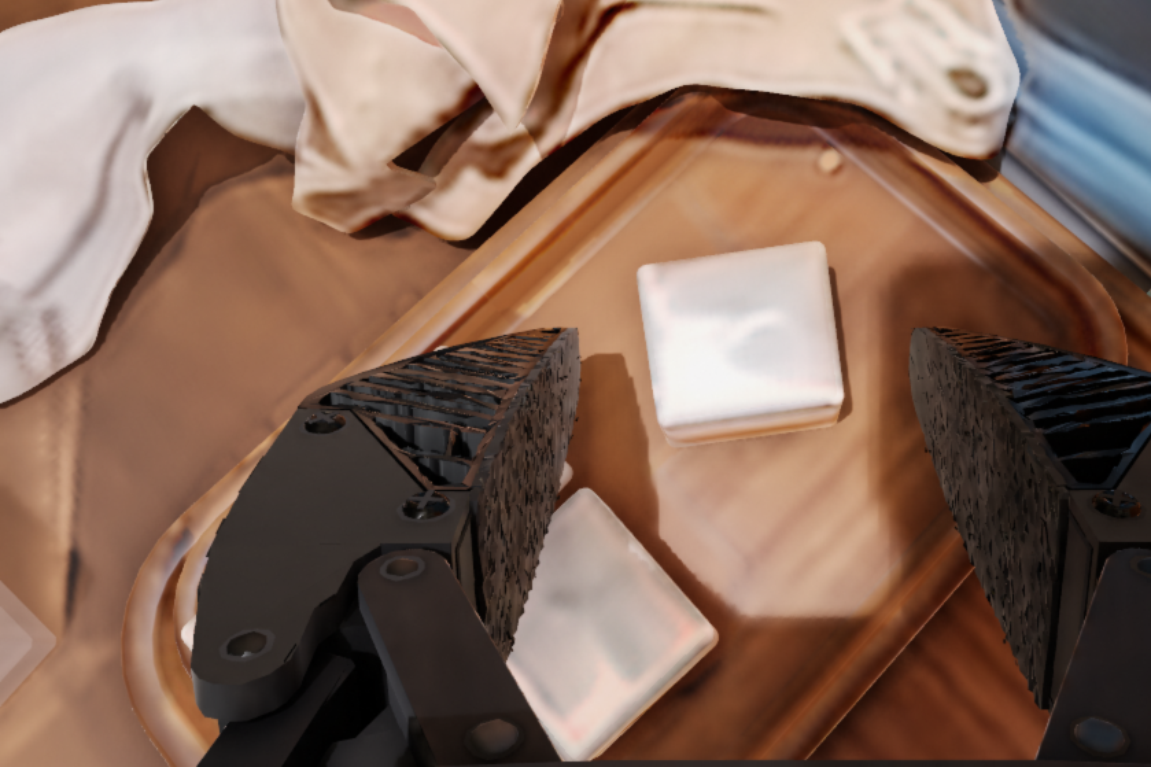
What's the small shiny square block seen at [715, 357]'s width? about 3.1 cm
